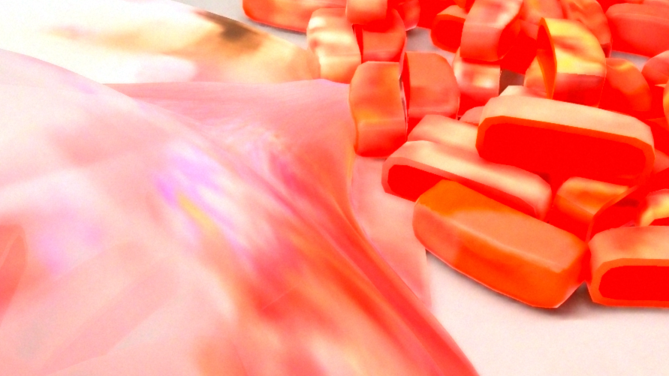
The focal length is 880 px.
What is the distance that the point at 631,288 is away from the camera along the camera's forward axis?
0.156 meters

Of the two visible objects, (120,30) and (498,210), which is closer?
(498,210)

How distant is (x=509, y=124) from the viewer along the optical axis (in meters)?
0.176

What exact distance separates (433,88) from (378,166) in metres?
0.025

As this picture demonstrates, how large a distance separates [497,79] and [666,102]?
38 millimetres

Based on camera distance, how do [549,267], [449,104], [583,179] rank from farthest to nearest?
1. [449,104]
2. [583,179]
3. [549,267]

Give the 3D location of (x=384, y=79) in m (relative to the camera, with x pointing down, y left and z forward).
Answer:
(-0.025, -0.011, 0.201)

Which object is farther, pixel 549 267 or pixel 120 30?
pixel 120 30

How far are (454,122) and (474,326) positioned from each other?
0.053 metres

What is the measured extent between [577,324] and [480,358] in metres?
0.020

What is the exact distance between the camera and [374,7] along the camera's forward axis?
0.724ft

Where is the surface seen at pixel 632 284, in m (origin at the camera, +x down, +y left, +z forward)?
(0.017, -0.053, 0.157)

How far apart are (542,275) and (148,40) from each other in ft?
0.442

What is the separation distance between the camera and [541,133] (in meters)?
0.176

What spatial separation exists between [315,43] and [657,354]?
0.113 meters

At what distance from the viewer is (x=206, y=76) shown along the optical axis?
0.723 feet

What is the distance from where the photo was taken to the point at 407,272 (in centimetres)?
15.8

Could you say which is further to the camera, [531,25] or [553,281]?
[531,25]

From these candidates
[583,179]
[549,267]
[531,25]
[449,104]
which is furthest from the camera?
[531,25]

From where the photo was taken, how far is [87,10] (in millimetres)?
252

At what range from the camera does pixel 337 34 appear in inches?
8.73

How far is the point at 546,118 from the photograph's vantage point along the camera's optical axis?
166 millimetres

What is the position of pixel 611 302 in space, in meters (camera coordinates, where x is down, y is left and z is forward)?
(0.020, -0.049, 0.154)
